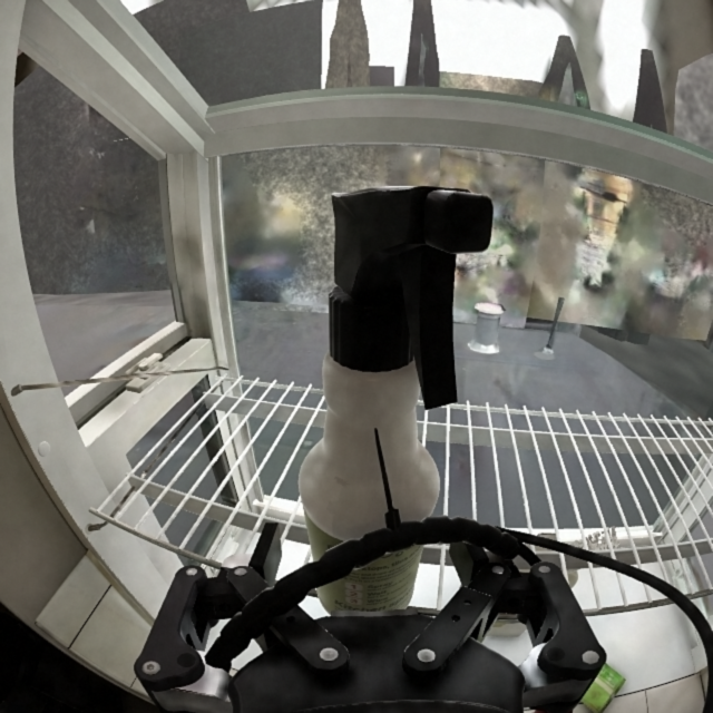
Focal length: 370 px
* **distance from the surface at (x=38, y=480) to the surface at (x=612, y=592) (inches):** 33
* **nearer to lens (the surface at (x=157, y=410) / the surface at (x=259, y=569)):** surface at (x=259, y=569)
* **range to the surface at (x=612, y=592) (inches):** 18
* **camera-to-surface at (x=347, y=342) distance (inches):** 5
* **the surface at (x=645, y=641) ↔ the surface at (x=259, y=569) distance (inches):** 27
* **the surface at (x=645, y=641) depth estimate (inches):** 13
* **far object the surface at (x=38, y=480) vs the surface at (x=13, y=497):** surface at (x=38, y=480)
